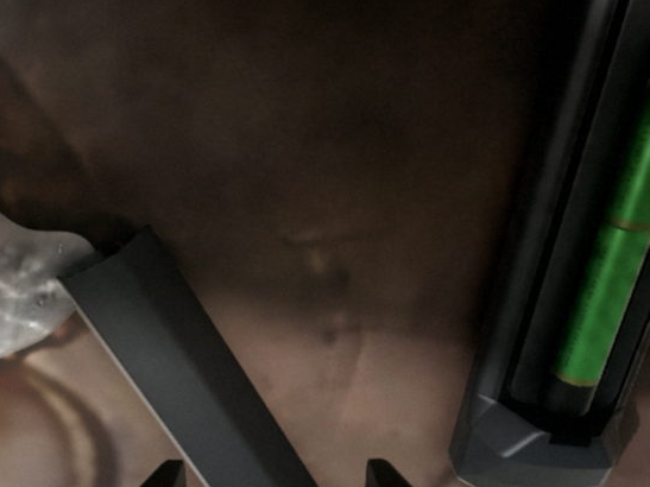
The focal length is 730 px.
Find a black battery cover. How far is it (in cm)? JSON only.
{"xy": [190, 360], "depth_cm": 22.3}
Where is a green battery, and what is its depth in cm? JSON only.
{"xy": [574, 359], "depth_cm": 20.8}
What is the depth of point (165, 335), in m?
0.219
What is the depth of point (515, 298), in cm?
21.3
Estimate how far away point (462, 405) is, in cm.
23.9
